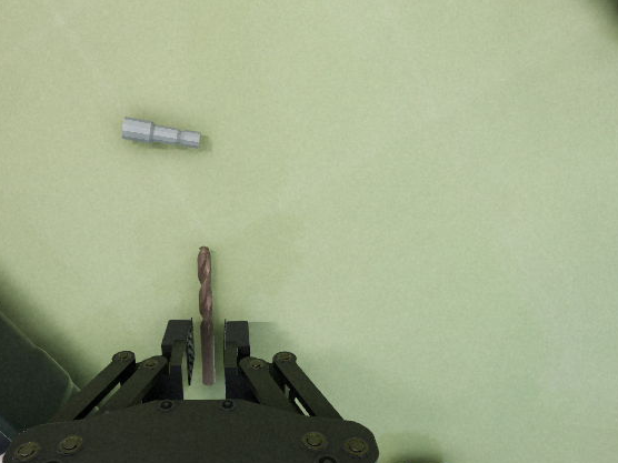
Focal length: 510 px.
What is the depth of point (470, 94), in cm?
16.9
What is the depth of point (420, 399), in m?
0.217
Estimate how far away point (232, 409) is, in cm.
13.6
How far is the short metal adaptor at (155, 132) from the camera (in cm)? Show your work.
True size ≈ 2.5 cm
Opposite edges: (122, 127), (200, 140)
Apparent size = √((200 - 122)² + (140 - 127)²) = 79 px
Depth = focal length × true size / apparent size = 510 × 2.5 / 79 = 16.1 cm
